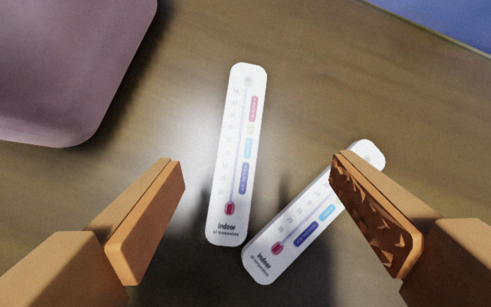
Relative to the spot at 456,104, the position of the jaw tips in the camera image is lower.
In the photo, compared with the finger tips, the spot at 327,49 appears higher.
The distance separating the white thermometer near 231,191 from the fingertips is 3 in.
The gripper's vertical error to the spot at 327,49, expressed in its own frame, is 2 in up.
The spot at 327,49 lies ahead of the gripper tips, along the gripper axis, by 6 in.
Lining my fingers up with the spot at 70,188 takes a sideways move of 5 in left.
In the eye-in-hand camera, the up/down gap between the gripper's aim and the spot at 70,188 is 2 in down.
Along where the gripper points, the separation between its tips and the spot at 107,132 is 3 in.
